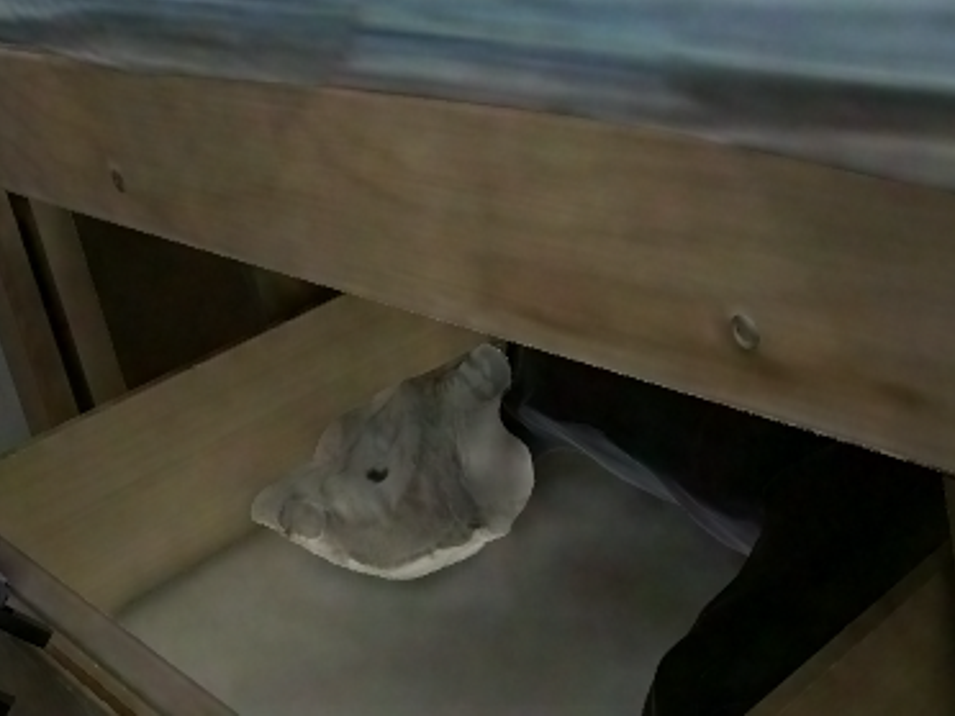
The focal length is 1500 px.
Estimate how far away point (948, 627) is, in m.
0.658
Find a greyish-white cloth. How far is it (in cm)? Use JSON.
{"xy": [383, 494], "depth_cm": 101.2}
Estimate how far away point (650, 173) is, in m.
0.535
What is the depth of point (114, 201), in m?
0.914
